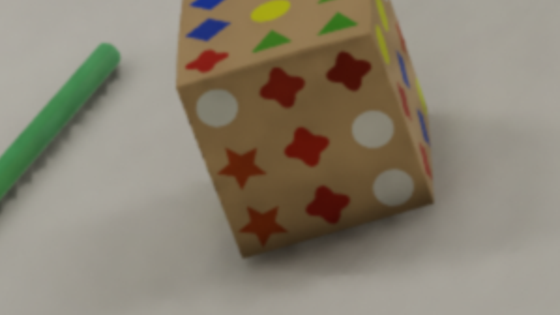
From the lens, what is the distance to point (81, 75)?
1.236m

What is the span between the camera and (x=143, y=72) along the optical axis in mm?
1243

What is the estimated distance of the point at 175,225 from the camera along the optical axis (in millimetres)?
1154

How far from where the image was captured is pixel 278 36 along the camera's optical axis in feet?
3.627

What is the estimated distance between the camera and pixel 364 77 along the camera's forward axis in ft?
3.605

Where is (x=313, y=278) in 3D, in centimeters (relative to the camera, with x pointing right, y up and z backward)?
(0.9, -3.1, -110.4)

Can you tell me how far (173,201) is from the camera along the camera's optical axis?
116.6 centimetres

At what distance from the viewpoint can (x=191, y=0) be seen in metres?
1.142

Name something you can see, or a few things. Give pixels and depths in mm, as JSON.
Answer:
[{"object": "wooden cube", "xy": [270, 132], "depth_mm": 1107}]

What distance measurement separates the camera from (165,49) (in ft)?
4.104

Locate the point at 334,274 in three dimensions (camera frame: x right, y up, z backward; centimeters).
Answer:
(1.4, -3.0, -110.2)

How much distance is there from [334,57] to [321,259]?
0.054m

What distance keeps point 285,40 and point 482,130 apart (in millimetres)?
71

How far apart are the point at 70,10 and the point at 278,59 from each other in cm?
21.0

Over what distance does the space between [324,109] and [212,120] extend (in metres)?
0.029
